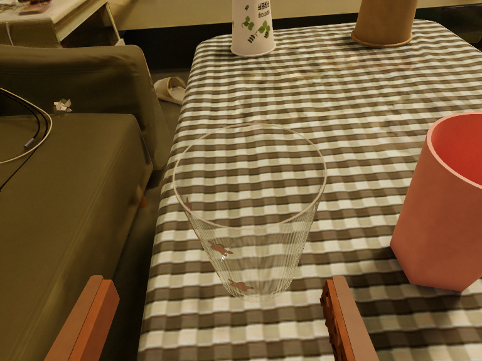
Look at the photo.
* **end effector tip to the white paper cup at (248, 39) distance:** 42.7 centimetres
* **the clear cup at (261, 169) L/R of the jaws:** Right
* **the point at (427, 148) lateral offset from jaws:** Right 10.0 centimetres
* **tool tip to the clear cup at (261, 169) along axis:** 9.7 centimetres
* **sideways move to the point at (481, 143):** Right 14.5 centimetres
